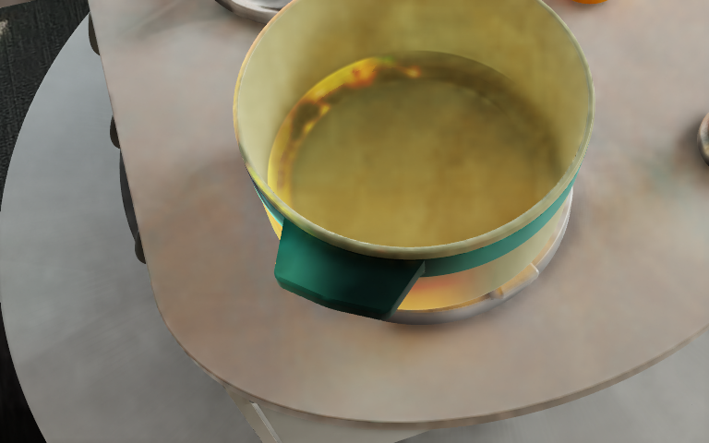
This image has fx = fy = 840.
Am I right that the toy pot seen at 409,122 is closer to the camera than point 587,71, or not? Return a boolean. false
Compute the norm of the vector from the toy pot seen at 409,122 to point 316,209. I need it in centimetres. Close to 5.6 centimetres.
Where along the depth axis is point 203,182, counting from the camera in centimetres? About 38.2 centimetres.
